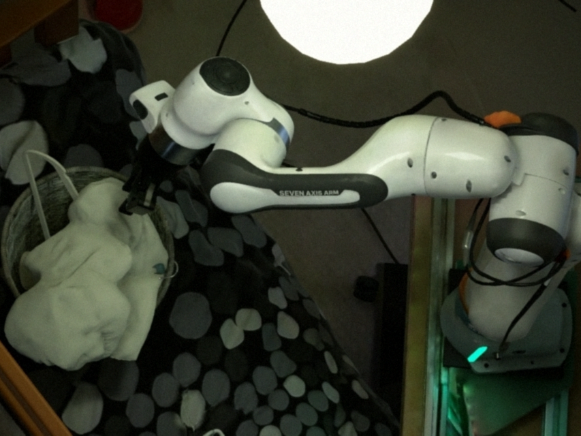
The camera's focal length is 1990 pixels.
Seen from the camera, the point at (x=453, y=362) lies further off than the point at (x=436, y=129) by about 0.67 meters.
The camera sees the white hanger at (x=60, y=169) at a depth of 3.08 meters.
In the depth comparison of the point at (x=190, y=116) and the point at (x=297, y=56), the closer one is the point at (x=190, y=116).
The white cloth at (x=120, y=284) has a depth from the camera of 3.18 meters.
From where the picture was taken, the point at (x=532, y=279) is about 2.94 meters away.
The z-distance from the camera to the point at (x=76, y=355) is 3.05 meters.
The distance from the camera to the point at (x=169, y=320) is 3.40 meters.
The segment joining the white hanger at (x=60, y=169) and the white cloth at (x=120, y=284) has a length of 0.22 meters.
